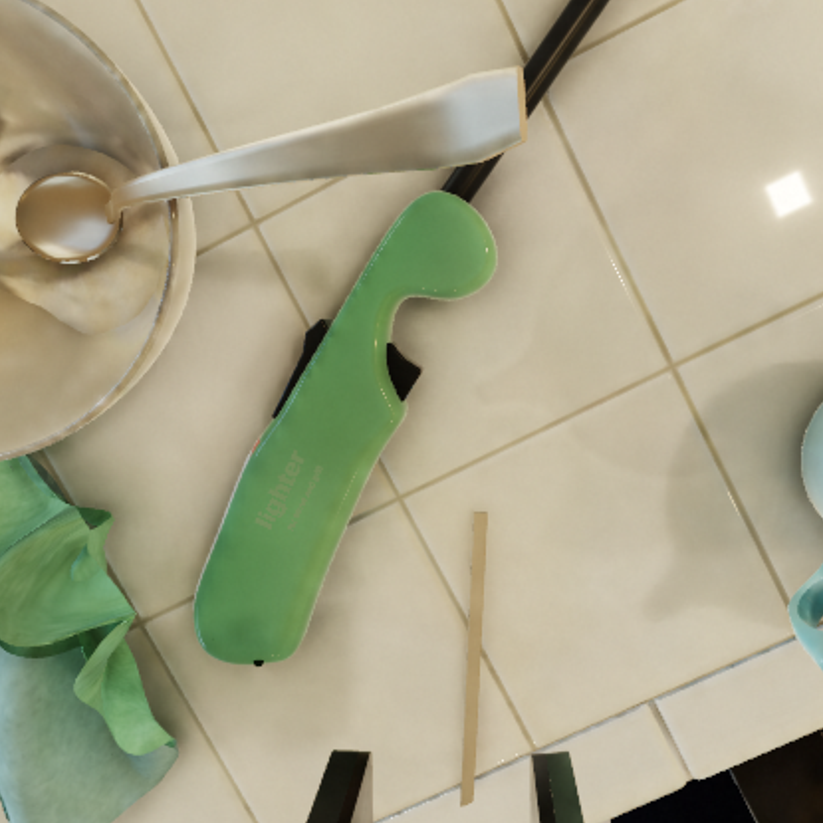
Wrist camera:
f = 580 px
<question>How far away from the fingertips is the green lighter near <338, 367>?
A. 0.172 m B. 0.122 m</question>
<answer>B</answer>
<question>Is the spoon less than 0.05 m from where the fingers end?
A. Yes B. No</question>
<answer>B</answer>
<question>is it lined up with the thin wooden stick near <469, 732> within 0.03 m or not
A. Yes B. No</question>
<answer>B</answer>
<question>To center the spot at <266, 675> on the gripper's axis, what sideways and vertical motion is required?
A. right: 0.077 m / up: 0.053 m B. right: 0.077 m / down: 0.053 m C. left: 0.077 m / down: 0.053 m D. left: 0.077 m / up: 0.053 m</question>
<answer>C</answer>
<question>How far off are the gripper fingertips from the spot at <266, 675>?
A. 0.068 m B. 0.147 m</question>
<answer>B</answer>
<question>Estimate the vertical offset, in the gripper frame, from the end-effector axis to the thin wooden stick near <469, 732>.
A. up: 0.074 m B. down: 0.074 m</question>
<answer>B</answer>
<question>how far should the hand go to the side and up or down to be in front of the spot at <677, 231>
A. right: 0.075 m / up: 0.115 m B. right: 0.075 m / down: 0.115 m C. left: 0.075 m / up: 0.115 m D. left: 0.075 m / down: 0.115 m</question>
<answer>A</answer>
